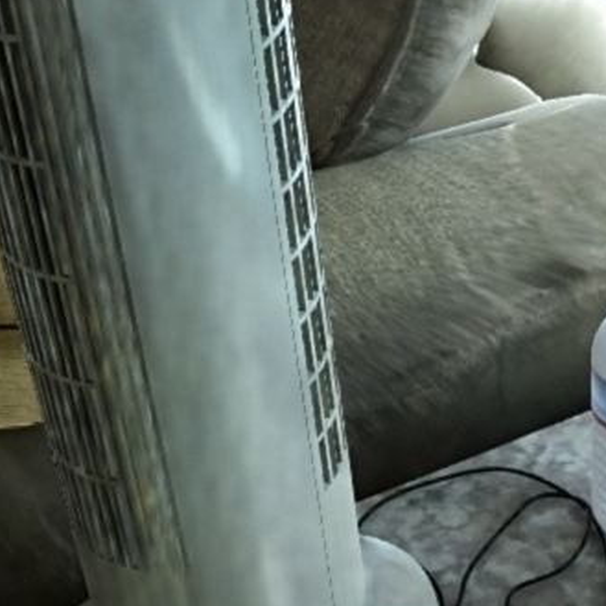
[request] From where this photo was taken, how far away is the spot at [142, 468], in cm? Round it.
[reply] 96
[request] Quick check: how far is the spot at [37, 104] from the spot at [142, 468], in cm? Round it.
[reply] 22
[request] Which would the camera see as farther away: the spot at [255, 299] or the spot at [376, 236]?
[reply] spot at [376, 236]
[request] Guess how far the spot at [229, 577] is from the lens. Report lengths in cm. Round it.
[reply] 101
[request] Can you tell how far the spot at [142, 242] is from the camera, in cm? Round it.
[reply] 87
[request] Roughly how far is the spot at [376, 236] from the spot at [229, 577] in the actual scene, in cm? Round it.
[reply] 37
